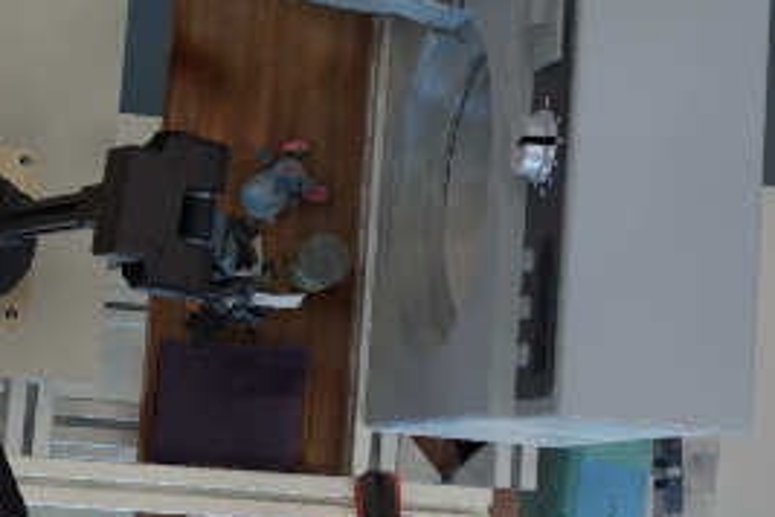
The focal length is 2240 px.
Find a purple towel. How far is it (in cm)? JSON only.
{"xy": [224, 390], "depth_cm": 185.0}
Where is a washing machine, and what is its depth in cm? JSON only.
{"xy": [613, 245], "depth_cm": 145.0}
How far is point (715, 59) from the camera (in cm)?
148.3
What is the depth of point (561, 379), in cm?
143.1
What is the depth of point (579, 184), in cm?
144.9
